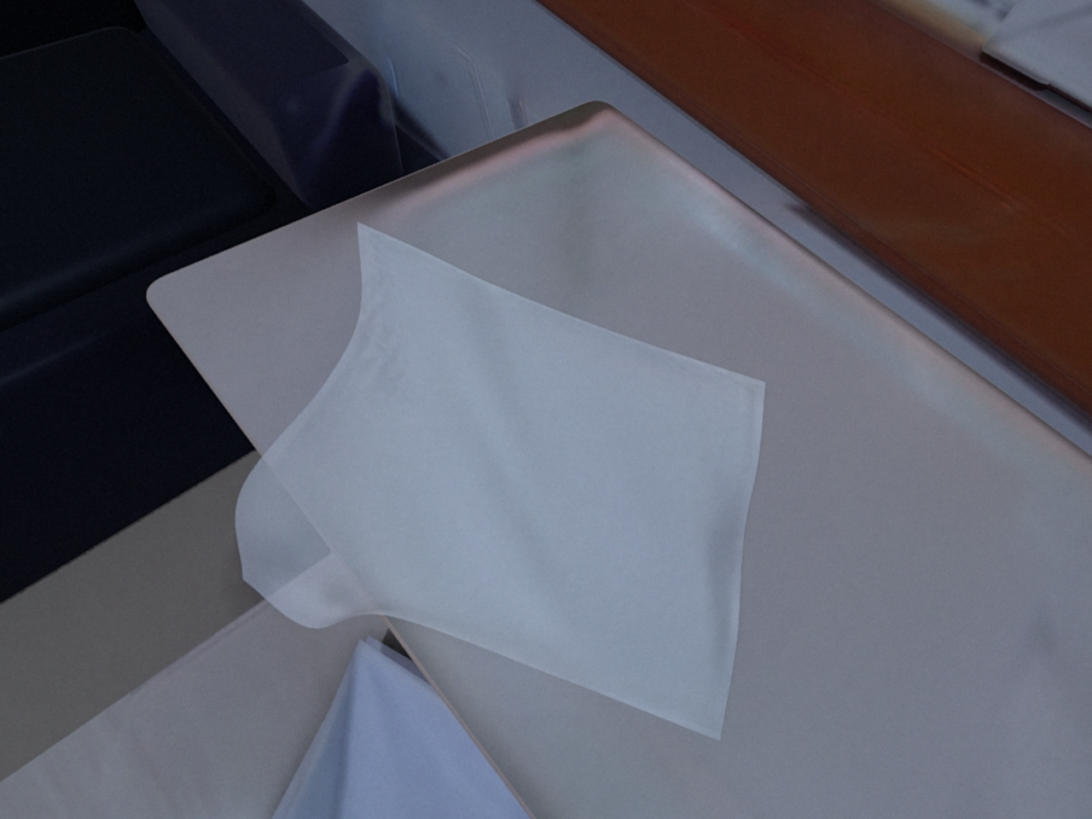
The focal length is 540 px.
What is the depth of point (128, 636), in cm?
95.9
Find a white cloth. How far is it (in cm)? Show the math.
Pixel: (516, 525)
Edge pixels: (301, 412), (740, 585)
Span in pixels = sqrt((740 - 301)^2 + (585 - 412)^2) = 472 px
True span ≈ 11.6 cm
Depth = focal length * true span / span in pixels = 540 * 11.6 / 472 = 13.3 cm
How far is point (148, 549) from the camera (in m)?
1.03
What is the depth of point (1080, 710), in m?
0.12
